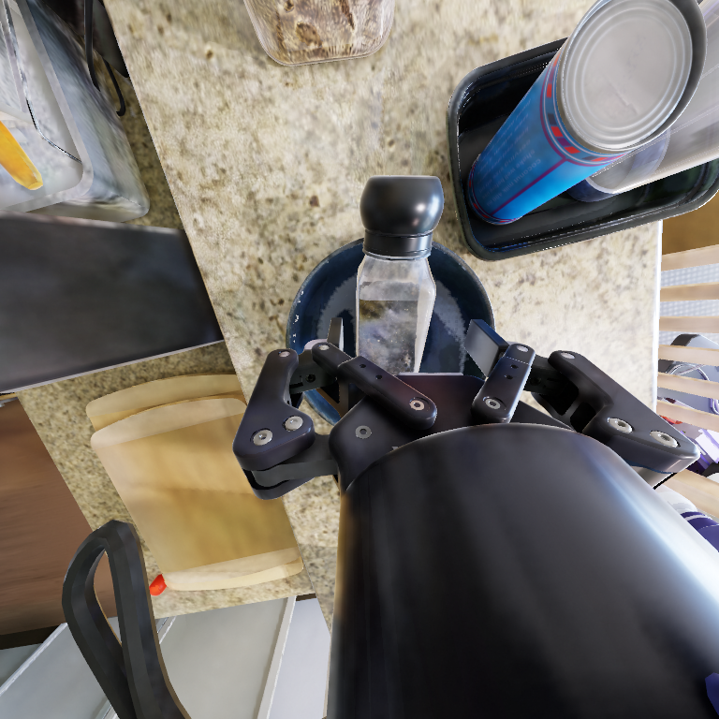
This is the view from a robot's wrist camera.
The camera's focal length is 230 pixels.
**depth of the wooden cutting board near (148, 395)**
It's about 38.7cm away.

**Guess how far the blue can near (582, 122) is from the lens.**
Around 12.6cm.

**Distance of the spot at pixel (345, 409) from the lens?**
Its depth is about 10.6cm.

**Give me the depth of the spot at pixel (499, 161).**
The camera is 17.6cm from the spot at pixel (499, 161).

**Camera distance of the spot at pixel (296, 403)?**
About 11.2cm.

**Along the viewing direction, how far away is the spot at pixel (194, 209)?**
Around 23.8cm.

